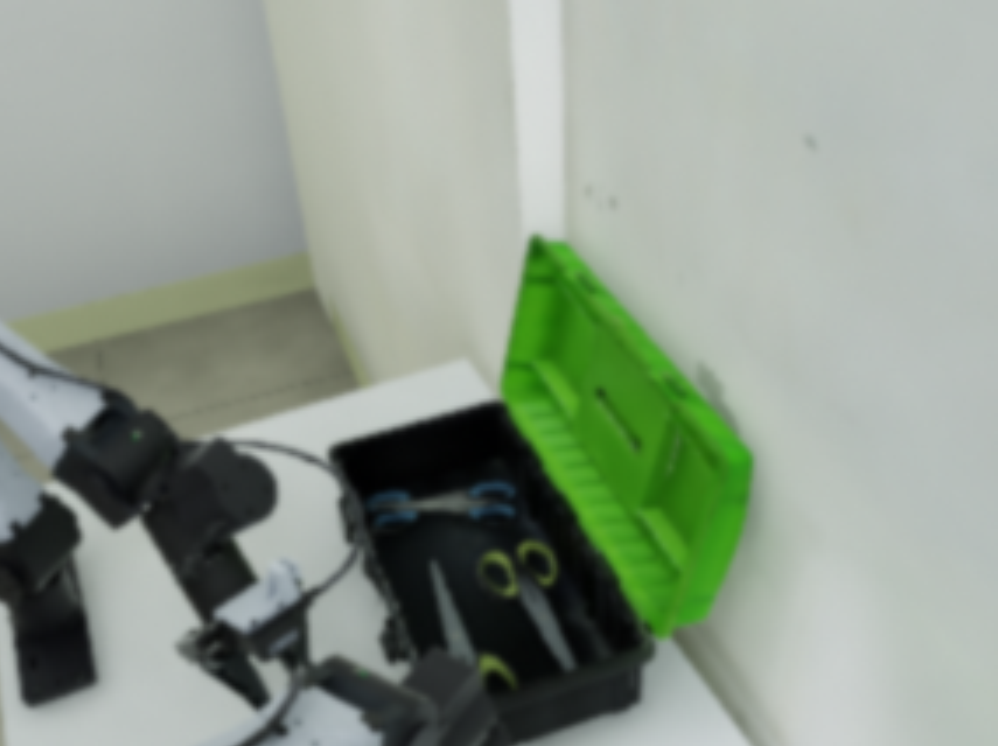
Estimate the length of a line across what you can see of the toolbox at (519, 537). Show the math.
Actual span ~ 34.3 cm
Edges: (400, 661), (680, 371)
Apparent span = sqrt((680 - 400)**2 + (661 - 371)**2) = 403 px
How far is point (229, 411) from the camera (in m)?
2.574
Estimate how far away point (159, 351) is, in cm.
278.4
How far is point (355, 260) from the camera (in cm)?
222.2
